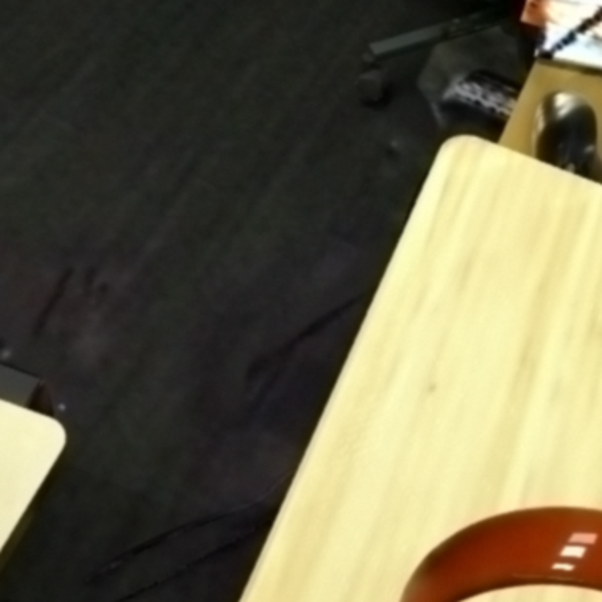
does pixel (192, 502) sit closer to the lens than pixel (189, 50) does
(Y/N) Y
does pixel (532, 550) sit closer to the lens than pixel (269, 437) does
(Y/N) Y
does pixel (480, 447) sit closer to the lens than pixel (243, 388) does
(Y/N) Y
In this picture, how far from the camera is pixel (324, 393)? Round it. Roughly 5 feet
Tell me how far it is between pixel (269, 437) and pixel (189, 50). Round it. Roughly 3 feet
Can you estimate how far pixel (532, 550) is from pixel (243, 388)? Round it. Roughly 4 feet
